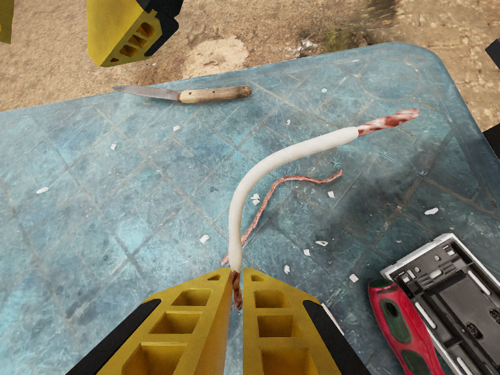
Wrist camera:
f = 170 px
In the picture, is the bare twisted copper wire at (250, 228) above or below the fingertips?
Above.

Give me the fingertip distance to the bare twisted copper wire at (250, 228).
8.9 cm.

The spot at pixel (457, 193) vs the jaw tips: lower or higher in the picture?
Higher.

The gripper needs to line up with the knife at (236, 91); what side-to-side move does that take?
1.3 cm left.

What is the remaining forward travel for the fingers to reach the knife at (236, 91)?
19.6 cm.

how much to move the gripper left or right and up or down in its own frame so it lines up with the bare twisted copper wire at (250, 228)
0.7 cm right and 2.6 cm down.

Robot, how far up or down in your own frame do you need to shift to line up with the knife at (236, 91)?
12.3 cm up.

